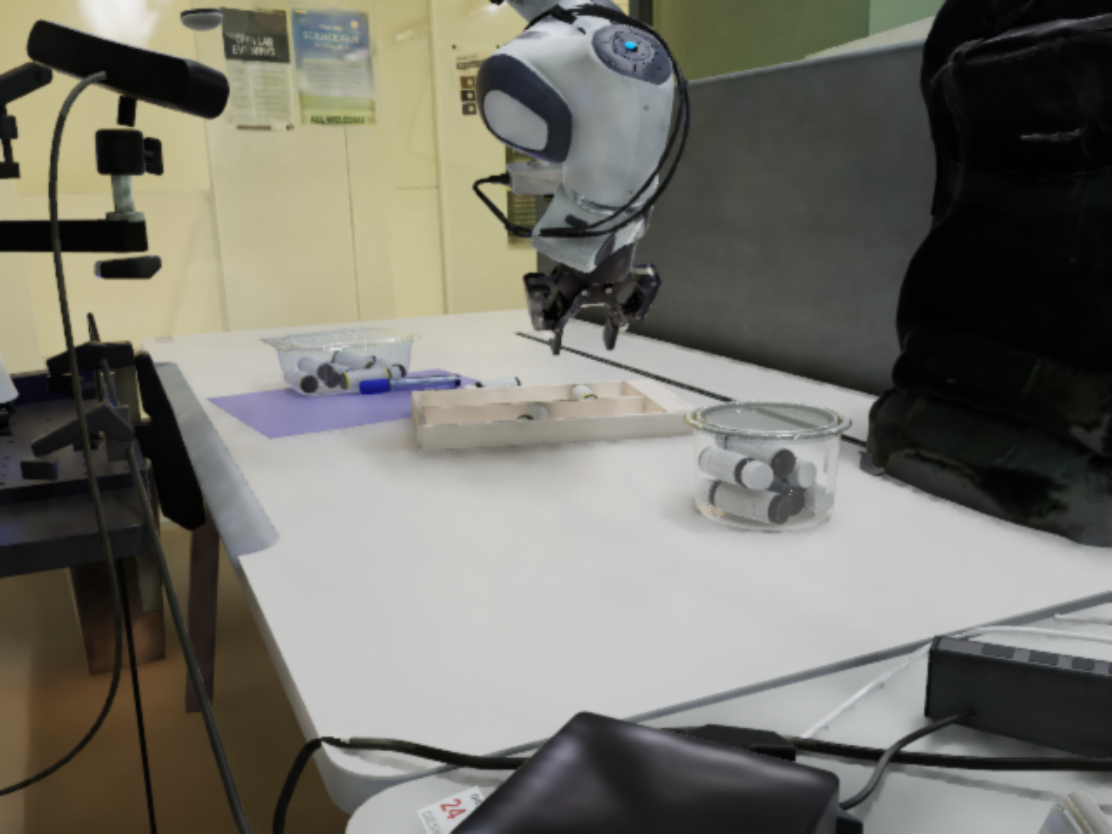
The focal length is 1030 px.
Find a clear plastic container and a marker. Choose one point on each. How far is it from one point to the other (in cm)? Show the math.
Clear plastic container: pixel (299, 353), depth ~ 126.7 cm
Marker: pixel (407, 384), depth ~ 130.2 cm
Difference across the image ~ 13.3 cm
Depth difference = 130.2 - 126.7 = 3.5 cm
Total distance = sqrt(difference across the image**2 + depth difference**2) = sqrt(13.3**2 + 3.5**2) = 13.8 cm
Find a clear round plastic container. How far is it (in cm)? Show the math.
Pixel: (732, 475)
Edge pixels: (695, 471), (837, 474)
Apparent size = sqrt((837 - 695)**2 + (474 - 471)**2) = 142 px
True size ~ 10.7 cm
Depth = focal length * true size / apparent size = 1030 * 10.7 / 142 = 77.6 cm
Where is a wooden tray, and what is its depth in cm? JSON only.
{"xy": [464, 407], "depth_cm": 110.0}
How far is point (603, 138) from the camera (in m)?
0.867
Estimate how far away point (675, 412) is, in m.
1.047
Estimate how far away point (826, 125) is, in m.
1.268
